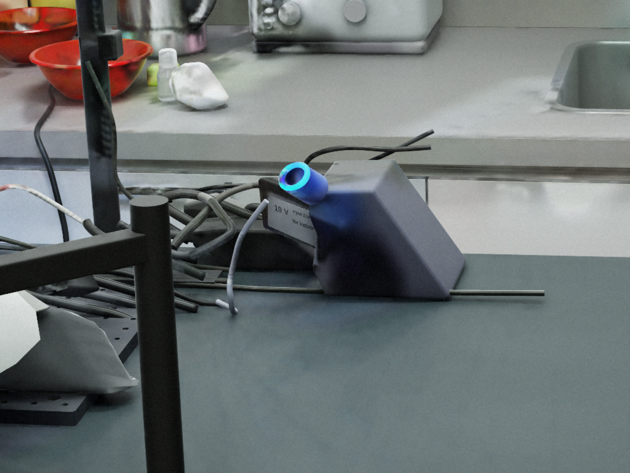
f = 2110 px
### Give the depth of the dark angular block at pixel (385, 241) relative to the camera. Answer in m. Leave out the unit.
1.92

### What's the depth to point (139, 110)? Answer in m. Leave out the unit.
2.79

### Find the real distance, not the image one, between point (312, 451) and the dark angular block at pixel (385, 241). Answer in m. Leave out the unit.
0.36

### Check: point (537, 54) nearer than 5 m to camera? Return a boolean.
True

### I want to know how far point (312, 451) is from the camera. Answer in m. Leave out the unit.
1.61

